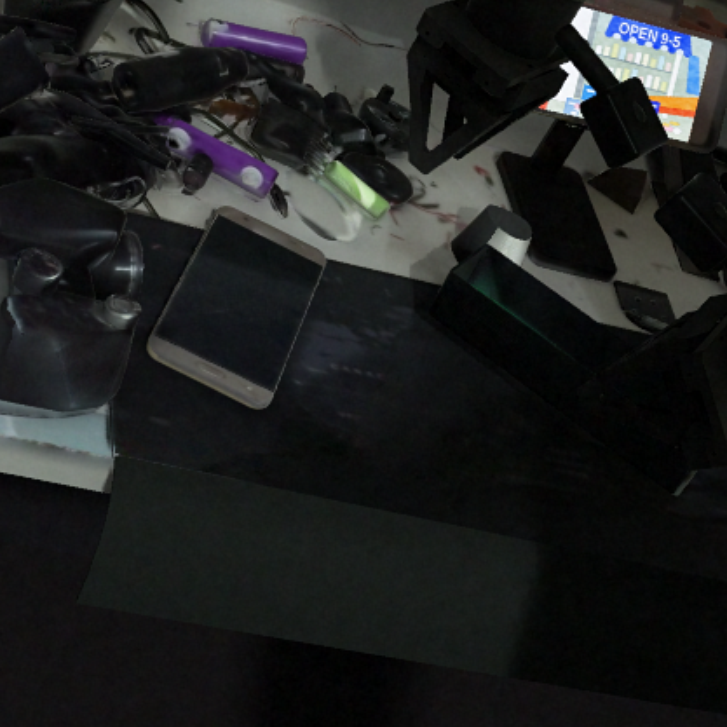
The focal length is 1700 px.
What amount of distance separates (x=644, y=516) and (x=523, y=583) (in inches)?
4.17

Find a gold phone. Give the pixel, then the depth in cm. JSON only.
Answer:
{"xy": [239, 312], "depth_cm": 93.5}

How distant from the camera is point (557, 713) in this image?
1.887m

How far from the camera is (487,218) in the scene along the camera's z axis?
1061 mm

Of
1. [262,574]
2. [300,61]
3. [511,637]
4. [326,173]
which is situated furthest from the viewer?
[300,61]

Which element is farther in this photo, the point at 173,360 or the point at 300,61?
the point at 300,61

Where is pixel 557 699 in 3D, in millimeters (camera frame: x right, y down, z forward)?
(218, 378, 1902)

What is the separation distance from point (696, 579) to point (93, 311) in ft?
1.230

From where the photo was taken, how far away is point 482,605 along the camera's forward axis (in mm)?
896

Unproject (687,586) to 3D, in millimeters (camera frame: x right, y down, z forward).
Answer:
(182, 125, 946)

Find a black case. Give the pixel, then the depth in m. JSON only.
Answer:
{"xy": [555, 368], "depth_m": 0.959}

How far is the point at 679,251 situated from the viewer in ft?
3.939

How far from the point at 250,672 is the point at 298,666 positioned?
5.8 cm

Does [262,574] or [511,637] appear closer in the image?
[262,574]

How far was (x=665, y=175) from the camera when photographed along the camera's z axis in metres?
1.275

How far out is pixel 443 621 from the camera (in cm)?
89.4

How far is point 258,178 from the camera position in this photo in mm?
1023

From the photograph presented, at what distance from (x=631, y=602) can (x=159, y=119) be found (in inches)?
15.89

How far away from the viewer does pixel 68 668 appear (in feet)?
5.447
